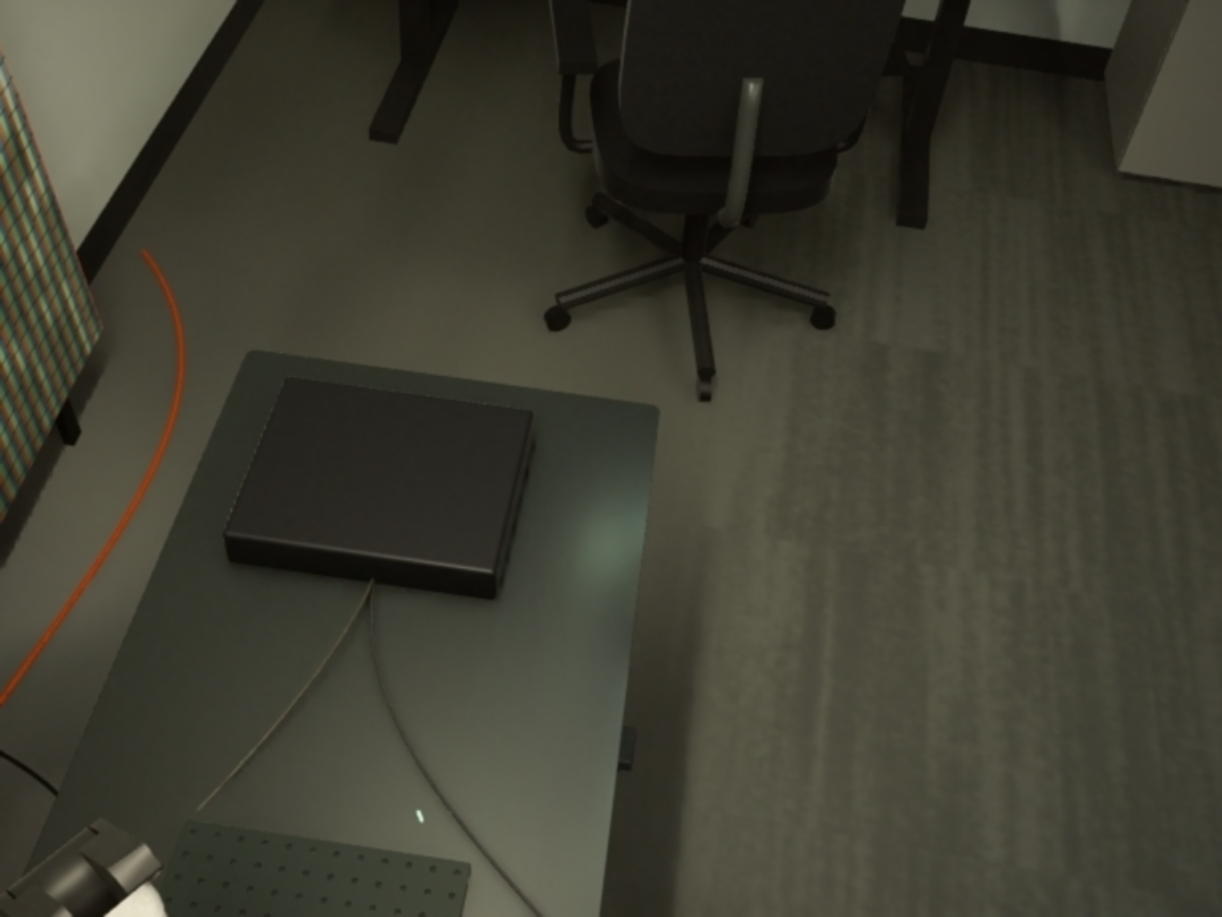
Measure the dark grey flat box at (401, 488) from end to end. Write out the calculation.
Physical span ≈ 33.5 cm
Endpoints: (248, 466), (517, 505)
Apparent span = √((517 - 248)² + (505 - 466)²) = 272 px
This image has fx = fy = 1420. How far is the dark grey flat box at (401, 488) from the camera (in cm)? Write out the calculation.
Distance from the camera = focal length × physical span / apparent span = 1420 × 33.5 / 272 = 174.9 cm
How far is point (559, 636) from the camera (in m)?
1.677
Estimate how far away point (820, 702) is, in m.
2.515
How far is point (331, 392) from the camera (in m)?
1.835
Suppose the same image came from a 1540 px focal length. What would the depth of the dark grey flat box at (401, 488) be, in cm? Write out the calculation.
Distance from the camera = focal length × physical span / apparent span = 1540 × 33.5 / 272 = 189.7 cm
